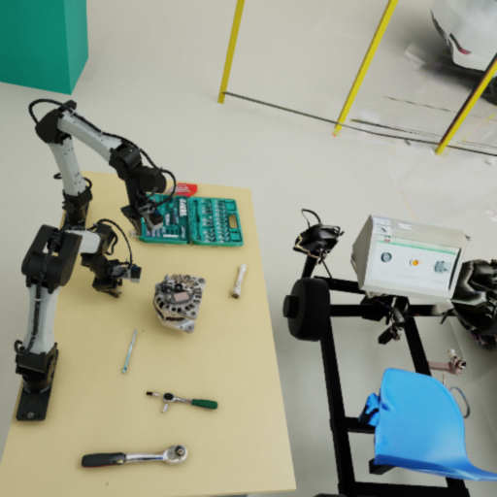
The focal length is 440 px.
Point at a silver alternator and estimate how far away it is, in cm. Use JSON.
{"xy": [184, 298], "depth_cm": 130.3}
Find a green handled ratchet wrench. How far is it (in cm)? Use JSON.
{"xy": [214, 406], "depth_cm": 124.5}
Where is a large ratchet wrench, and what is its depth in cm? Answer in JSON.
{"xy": [179, 457], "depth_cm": 112.9}
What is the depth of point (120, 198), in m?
1.73
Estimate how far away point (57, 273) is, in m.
0.98
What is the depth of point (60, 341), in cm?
128.9
